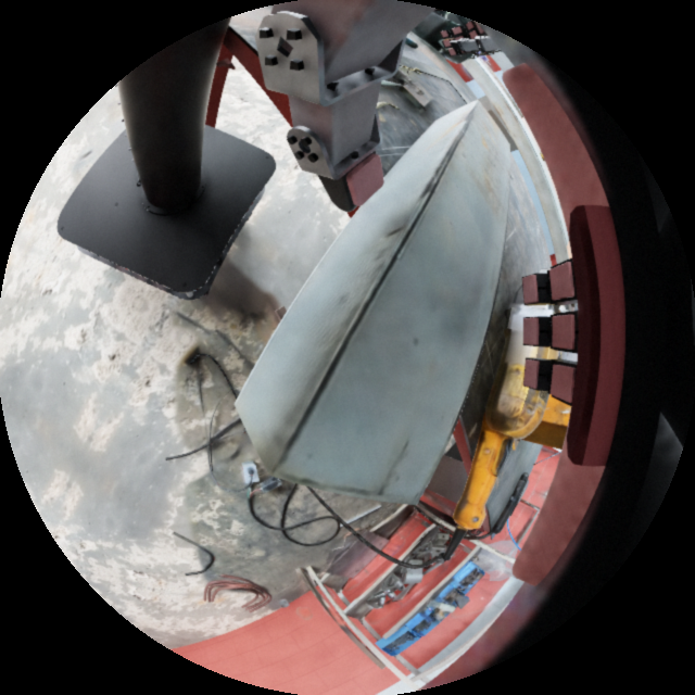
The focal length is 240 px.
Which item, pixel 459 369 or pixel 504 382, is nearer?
pixel 459 369

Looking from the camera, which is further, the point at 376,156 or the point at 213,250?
the point at 213,250

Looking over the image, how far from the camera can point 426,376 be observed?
11.6 centimetres

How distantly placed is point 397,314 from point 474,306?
0.228 ft

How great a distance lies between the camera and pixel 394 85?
8.62 inches

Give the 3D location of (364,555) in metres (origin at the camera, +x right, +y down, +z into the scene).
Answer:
(0.121, 1.501, 1.288)

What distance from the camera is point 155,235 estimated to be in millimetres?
446

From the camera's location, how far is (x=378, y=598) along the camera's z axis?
2.992 ft

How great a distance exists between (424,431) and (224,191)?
75.3 centimetres

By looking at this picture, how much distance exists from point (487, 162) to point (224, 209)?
0.65 m

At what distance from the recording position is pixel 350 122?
0.196 feet

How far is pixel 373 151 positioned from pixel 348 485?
0.15 m

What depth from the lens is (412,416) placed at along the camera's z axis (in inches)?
4.41

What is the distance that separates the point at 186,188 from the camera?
412 mm

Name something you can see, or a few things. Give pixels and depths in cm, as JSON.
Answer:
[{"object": "black power cord", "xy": [319, 498], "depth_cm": 52.9}]

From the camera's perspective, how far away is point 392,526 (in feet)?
4.73

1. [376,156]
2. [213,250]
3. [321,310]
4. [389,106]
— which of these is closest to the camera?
[376,156]

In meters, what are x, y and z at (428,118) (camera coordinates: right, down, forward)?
(0.140, -0.397, 0.268)
